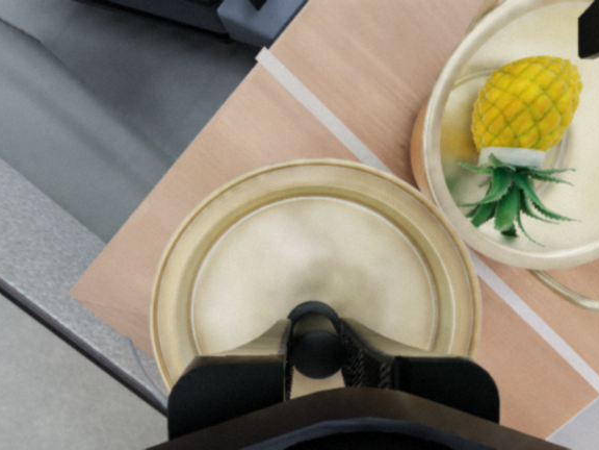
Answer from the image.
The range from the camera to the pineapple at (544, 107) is 17.3 cm.
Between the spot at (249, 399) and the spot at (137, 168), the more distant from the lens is the spot at (137, 168).
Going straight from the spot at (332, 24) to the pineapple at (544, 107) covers 15.7 cm.
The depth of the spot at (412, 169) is 23.0 cm.
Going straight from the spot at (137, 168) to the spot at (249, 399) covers 69.7 cm.
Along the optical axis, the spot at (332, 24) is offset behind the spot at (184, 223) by 8.5 cm.
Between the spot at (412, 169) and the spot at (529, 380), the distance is 24.1 cm.
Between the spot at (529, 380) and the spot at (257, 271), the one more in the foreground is the spot at (257, 271).
